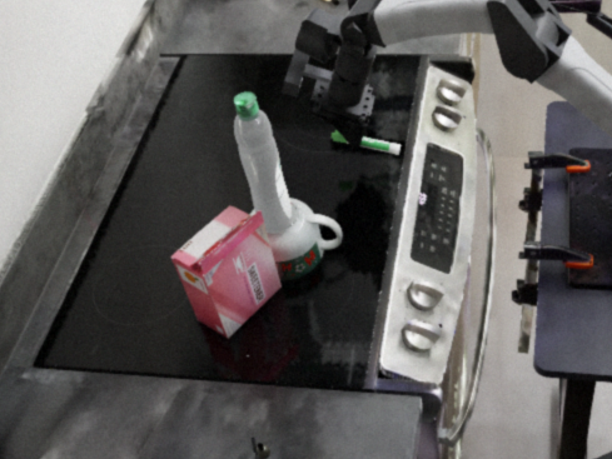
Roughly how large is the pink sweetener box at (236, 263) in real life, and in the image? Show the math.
Actual size ≈ 15.5 cm
Opposite edges: (191, 304), (267, 236)
Size in pixels = √((267 - 191)² + (304 - 236)²) = 102 px
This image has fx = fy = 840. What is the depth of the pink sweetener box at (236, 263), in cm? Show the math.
Depth = focal length × actual size / size in pixels = 840 × 15.5 / 102 = 127.6 cm
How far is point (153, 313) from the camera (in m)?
1.310
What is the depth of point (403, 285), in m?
1.299
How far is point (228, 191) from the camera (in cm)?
147.5
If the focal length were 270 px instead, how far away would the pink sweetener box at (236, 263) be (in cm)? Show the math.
Depth = focal length × actual size / size in pixels = 270 × 15.5 / 102 = 41.0 cm
